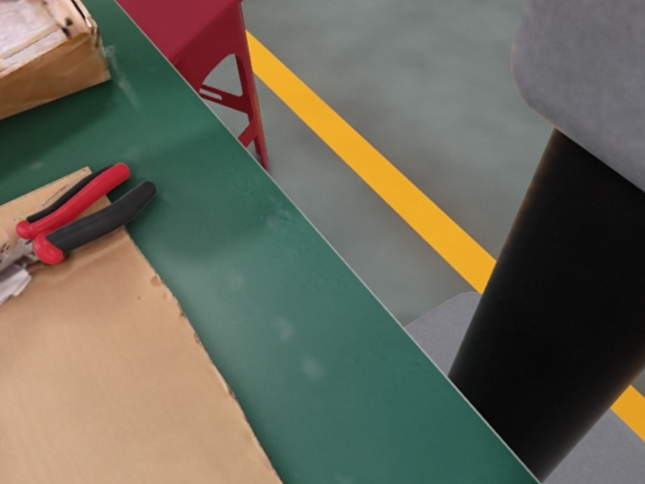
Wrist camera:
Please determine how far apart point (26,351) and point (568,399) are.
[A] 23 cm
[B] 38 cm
[B]
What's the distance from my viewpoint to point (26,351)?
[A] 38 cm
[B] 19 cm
[A]
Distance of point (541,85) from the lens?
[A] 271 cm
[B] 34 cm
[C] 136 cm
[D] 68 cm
[B]
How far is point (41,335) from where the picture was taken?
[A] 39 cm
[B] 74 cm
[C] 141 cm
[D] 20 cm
[A]
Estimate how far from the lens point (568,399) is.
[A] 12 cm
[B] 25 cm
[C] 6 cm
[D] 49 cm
[D]
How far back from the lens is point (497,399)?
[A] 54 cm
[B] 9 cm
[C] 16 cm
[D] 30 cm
[A]
